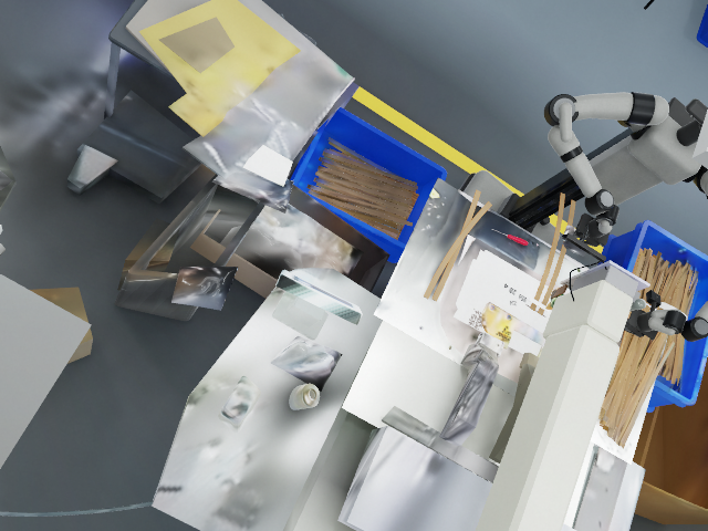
What's the depth of the shiny wrapper near [312, 363] in this frame? Answer: 220 centimeters
Please tell me the depth of point [426, 355] as seen from the camera. Answer: 228 centimeters
What's the 3D distance the flat sheet near [500, 301] to the shiny wrapper near [312, 363]? Answer: 63 centimeters
Could you estimate how far the brown stick near [628, 378] is from the camera? Answer: 247 centimeters
distance camera the flat sheet near [500, 301] Answer: 241 centimeters
